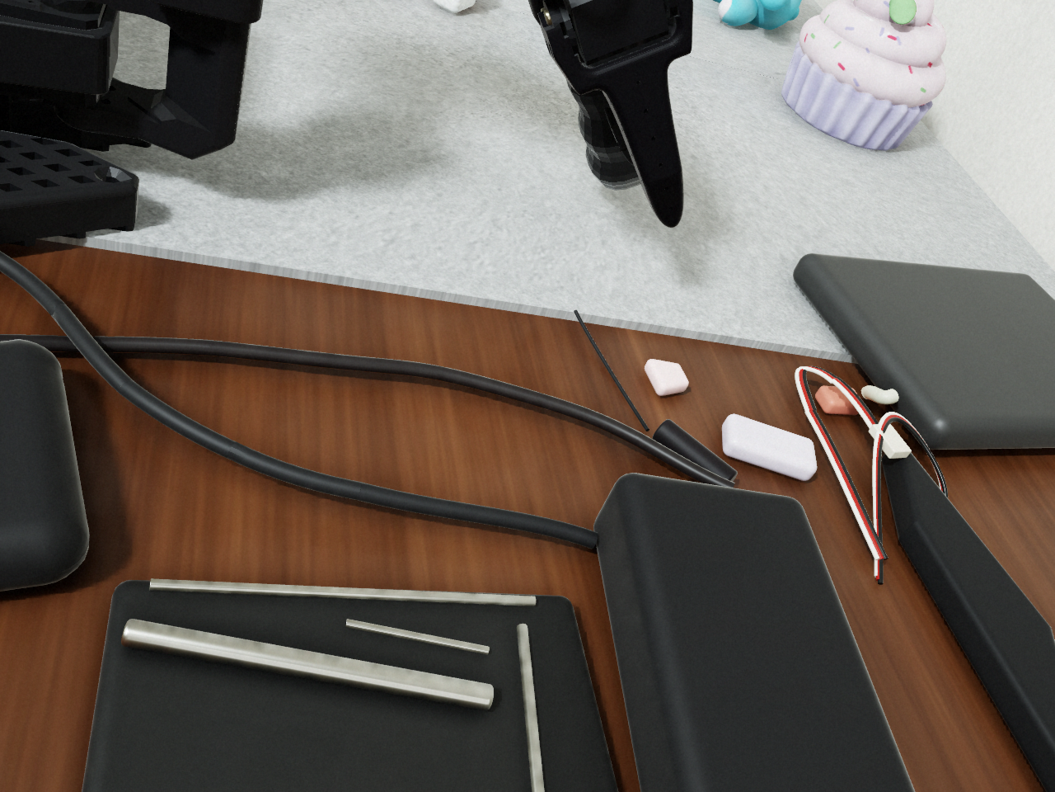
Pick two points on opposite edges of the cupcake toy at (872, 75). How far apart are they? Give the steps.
Real size ≈ 9.5 cm
Opposite edges: (785, 75), (945, 75)
Apparent size = 945 - 785 = 160 px
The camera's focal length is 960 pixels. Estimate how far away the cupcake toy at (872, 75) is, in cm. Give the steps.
Depth = focal length · real size / apparent size = 960 · 9.5 / 160 = 57.0 cm
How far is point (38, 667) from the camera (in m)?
0.212
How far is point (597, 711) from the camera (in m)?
0.238
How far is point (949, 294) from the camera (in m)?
0.445
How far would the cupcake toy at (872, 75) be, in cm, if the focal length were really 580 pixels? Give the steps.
Depth = focal length · real size / apparent size = 580 · 9.5 / 160 = 34.4 cm
